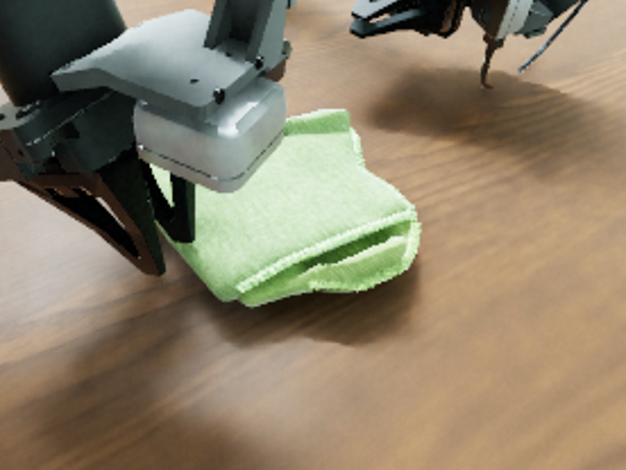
Taking depth into account, what's the distance between pixel (466, 466) and pixel (386, 384) in cm? Just the number.
4.9
Quick check: how far is pixel (205, 37) from pixel (100, 287) in cm? Just the number.
15.7
How much more remote from the camera is pixel (100, 287) than pixel (239, 39) in cm? Just the number.
8.8
Can you tell me whether pixel (466, 466) or pixel (225, 37) is closer to the camera?
pixel (225, 37)
